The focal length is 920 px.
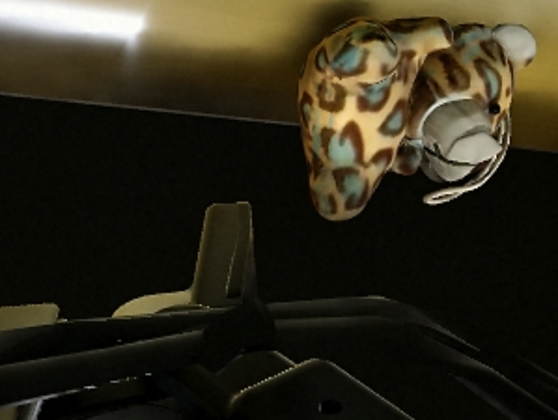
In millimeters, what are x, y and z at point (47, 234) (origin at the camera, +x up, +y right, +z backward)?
(-7, -66, -266)

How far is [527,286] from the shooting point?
0.34 meters

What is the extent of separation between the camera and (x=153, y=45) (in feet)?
0.80

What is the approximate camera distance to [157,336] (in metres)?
0.07

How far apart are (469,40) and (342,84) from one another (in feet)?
0.12

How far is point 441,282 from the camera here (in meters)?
0.32

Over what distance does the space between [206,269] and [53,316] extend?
0.03 meters

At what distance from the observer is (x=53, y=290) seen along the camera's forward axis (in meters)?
0.26

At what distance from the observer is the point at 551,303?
1.133ft

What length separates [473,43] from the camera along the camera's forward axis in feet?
0.77

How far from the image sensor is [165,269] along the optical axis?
0.28 meters

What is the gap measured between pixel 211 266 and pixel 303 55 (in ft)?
0.43

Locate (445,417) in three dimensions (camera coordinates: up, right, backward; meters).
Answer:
(-0.072, 0.057, -0.312)
